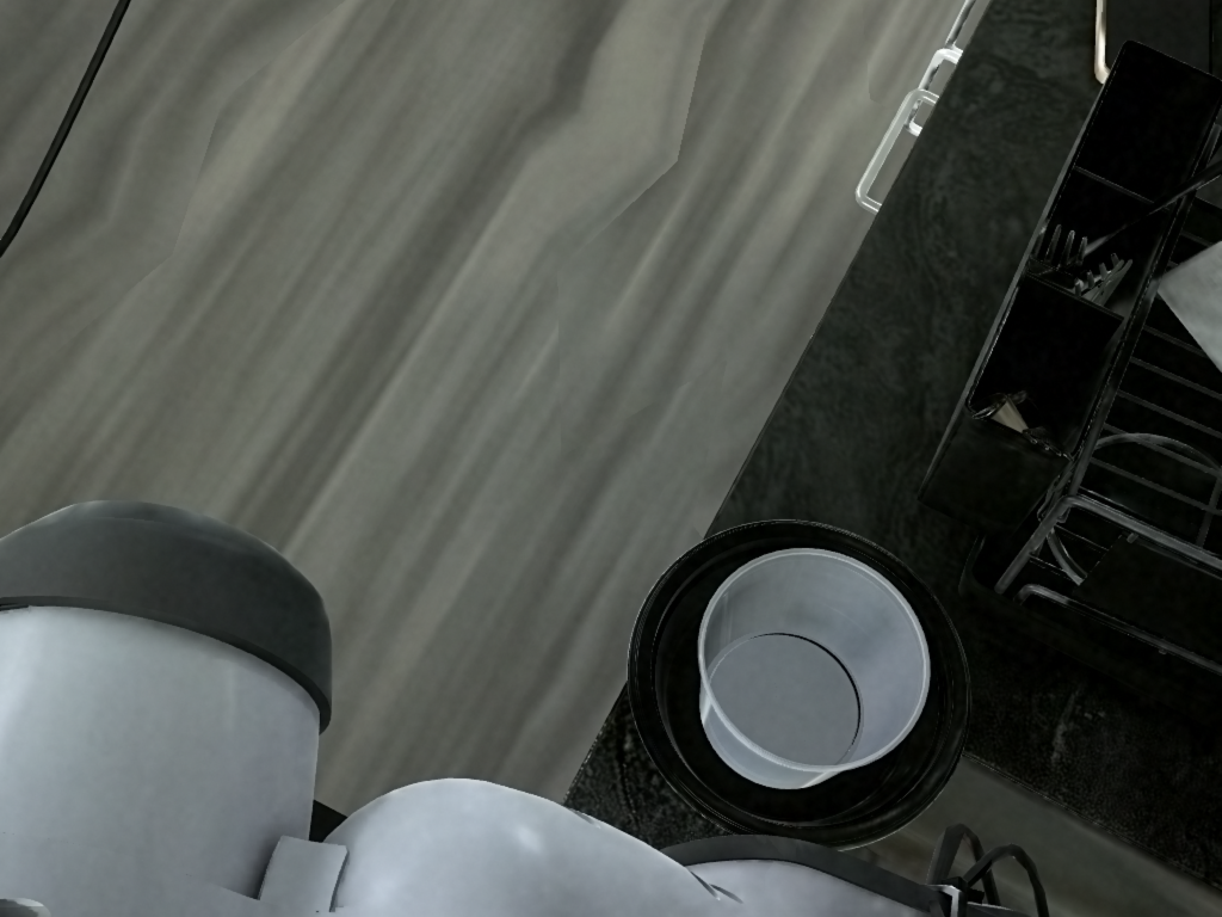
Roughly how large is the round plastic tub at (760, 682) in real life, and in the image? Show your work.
Physical size ≈ 11.8 cm
Edge pixels: (811, 548), (817, 782)
Size in pixels = √((817 - 811)² + (782 - 548)²) = 234 px
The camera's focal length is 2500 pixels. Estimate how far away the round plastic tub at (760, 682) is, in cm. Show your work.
Depth = focal length · physical size / size in pixels = 2500 · 11.8 / 234 = 126.1 cm
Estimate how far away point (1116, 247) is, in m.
1.33
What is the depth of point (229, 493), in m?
2.24
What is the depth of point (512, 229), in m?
2.40
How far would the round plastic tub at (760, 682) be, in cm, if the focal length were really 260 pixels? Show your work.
Depth = focal length · physical size / size in pixels = 260 · 11.8 / 234 = 13.1 cm
